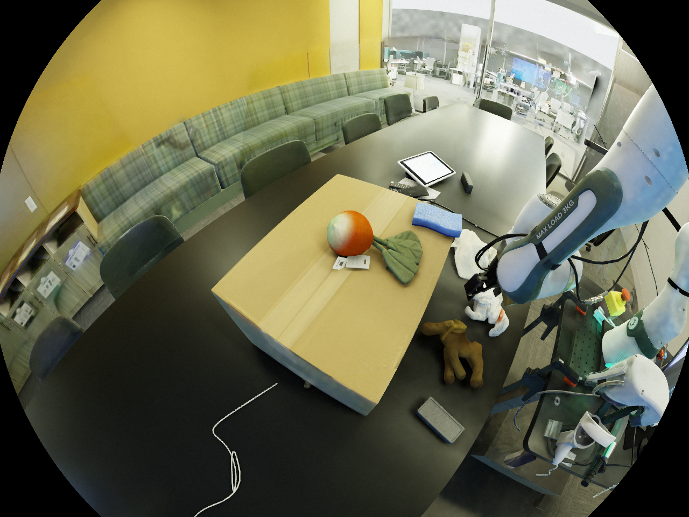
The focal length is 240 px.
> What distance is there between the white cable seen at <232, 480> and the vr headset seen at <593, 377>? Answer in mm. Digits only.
819
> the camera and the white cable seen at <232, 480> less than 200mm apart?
no
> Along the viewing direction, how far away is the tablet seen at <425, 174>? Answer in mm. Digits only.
1085
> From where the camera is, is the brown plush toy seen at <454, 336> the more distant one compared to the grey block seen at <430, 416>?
yes
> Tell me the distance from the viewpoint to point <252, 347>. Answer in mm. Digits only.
609
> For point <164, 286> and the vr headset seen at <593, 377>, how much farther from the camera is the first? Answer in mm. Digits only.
478
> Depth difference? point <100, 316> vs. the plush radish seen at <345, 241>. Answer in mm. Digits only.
200
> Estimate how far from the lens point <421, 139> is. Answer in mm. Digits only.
1493
